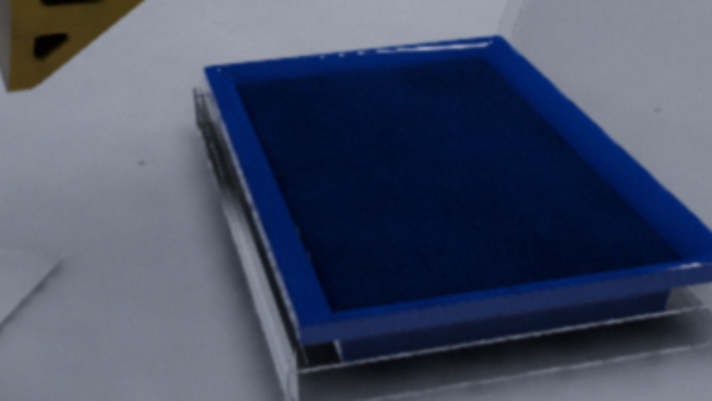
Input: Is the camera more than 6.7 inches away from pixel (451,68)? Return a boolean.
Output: True
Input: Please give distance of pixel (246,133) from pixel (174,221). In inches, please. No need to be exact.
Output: About 1 inch
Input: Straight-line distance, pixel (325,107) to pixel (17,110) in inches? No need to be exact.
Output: About 4 inches
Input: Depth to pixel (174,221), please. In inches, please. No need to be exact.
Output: About 11 inches
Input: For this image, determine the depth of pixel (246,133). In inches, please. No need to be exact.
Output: About 11 inches
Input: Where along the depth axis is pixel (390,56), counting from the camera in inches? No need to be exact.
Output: About 13 inches
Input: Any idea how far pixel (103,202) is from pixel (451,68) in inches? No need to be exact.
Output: About 4 inches
